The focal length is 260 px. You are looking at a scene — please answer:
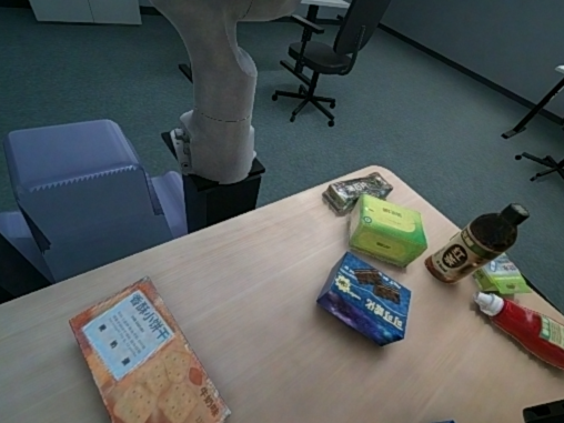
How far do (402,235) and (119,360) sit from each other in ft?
1.54

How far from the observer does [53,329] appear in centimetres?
33.3

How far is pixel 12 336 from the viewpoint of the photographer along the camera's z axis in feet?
1.04

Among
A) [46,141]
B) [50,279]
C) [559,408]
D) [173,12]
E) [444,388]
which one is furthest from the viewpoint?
[50,279]

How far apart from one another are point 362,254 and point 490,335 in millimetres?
264

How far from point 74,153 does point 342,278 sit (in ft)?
1.80

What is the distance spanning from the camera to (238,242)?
1.592 feet

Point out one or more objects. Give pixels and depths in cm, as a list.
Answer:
- dark patterned package [348, 192]: 59.3 cm
- red ketchup bottle [561, 341]: 43.8 cm
- dark bottle [459, 262]: 48.3 cm
- blue cookie package [353, 279]: 41.8 cm
- green tissue pack [388, 233]: 48.6 cm

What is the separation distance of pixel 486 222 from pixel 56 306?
26.42 inches

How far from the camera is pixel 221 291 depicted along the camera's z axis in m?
0.42

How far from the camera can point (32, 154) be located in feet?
1.58

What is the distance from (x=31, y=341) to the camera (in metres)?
0.32

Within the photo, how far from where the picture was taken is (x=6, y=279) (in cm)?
44.5

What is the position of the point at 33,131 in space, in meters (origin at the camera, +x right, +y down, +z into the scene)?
(-0.489, -0.154, 0.520)

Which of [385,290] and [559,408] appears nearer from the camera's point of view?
[559,408]

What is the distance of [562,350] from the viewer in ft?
1.41

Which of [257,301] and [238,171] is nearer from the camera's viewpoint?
[257,301]

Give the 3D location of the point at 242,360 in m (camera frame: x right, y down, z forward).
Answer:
(-0.055, 0.212, 0.356)
